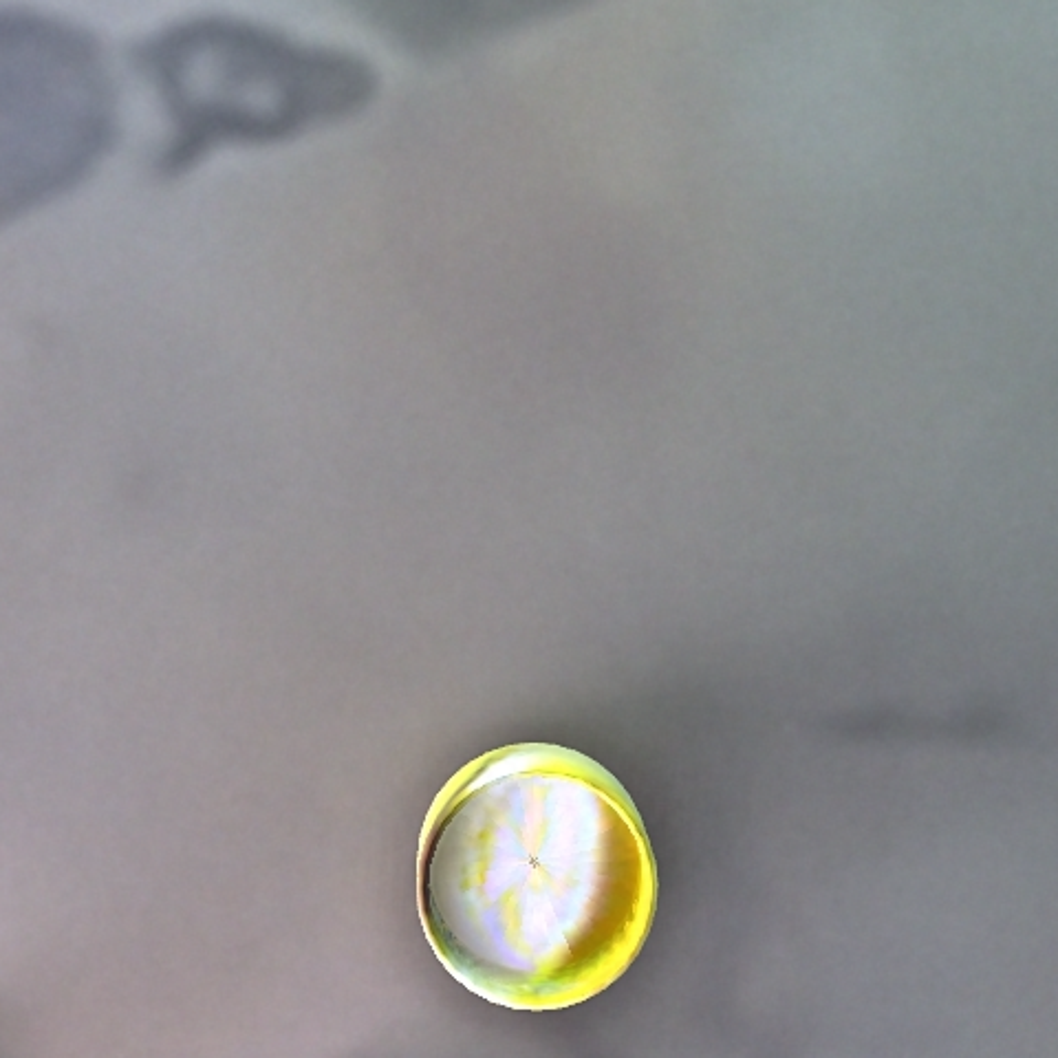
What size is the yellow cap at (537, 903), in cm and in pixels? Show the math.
True span ≈ 4.0 cm
Edge pixels: (537, 743), (537, 1008)
Span in the image = 1008 - 743 = 265 px
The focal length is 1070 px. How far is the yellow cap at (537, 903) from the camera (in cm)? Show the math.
Distance from the camera = focal length × true span / span in the image = 1070 × 4.0 / 265 = 16.2 cm
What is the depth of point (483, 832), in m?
0.178
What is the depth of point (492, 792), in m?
0.179
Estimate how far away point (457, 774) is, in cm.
17.8
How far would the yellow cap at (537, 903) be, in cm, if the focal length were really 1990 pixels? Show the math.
Distance from the camera = focal length × true span / span in the image = 1990 × 4.0 / 265 = 30.0 cm
